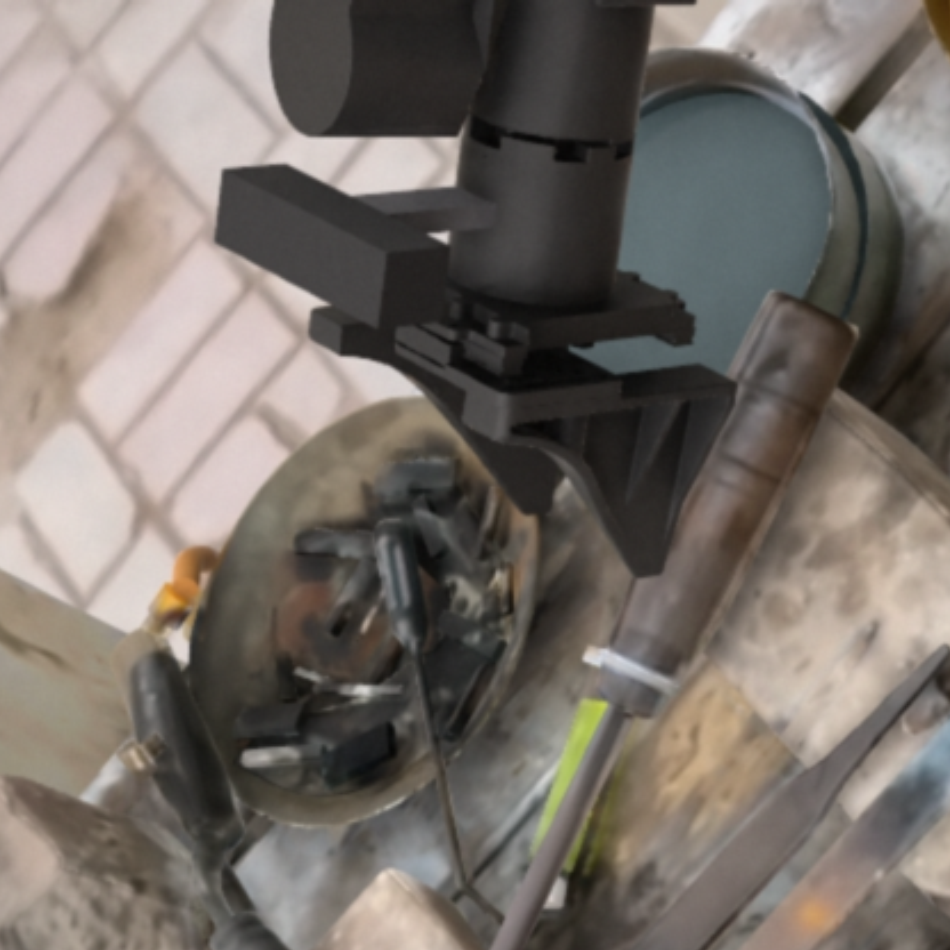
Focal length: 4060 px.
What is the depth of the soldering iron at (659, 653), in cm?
143.0
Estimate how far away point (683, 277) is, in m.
1.560
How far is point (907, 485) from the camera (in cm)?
141.9
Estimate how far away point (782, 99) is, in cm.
154.9
